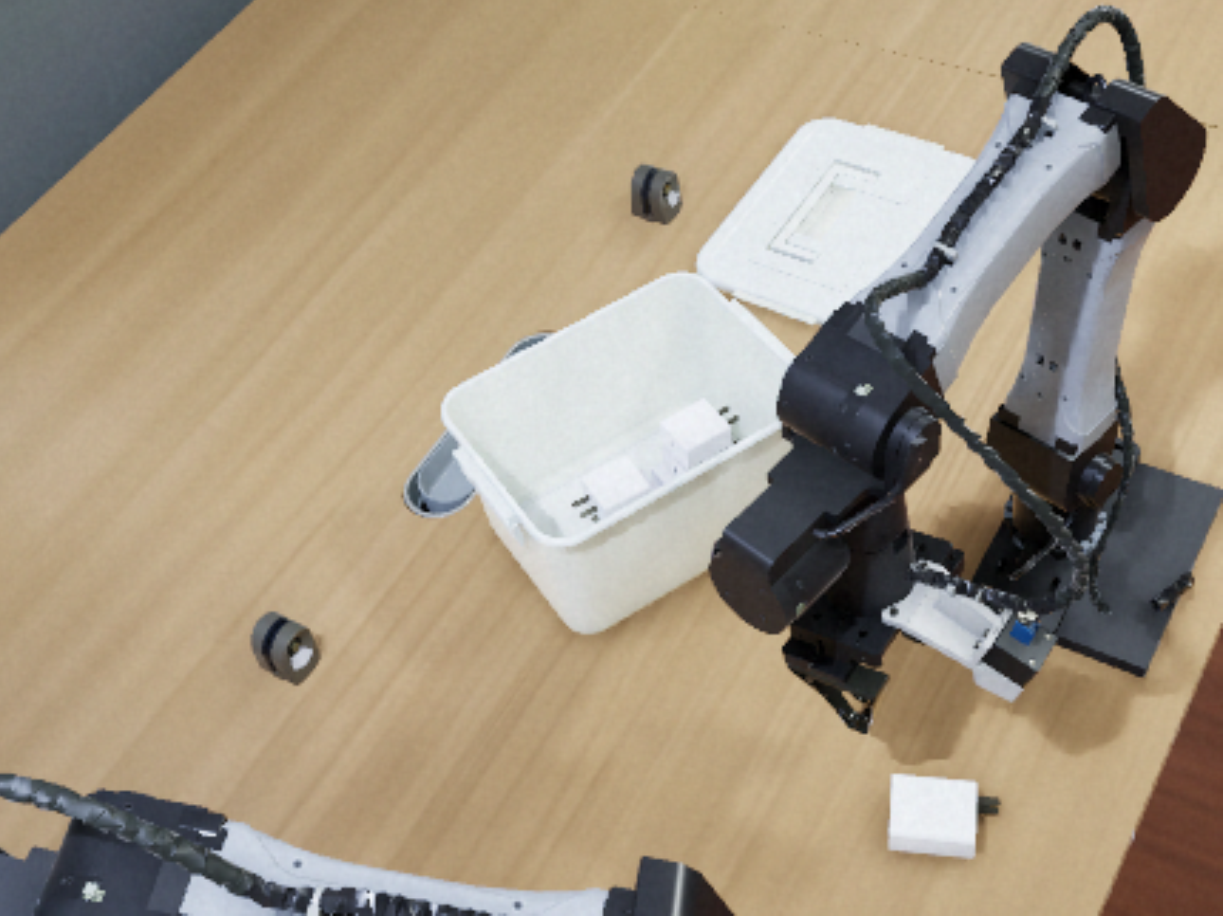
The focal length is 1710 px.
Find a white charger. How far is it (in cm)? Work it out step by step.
Location: (922, 826)
Opposite edges: (939, 855), (947, 780)
Size in pixels = √((947 - 939)² + (855 - 780)²) = 75 px
Actual size ≈ 5.0 cm
Distance = focal length · actual size / size in pixels = 1710 · 5.0 / 75 = 114.0 cm
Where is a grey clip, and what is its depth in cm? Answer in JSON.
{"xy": [274, 655], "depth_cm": 131.8}
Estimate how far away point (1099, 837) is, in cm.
115.4
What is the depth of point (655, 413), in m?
1.461
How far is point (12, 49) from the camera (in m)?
1.809
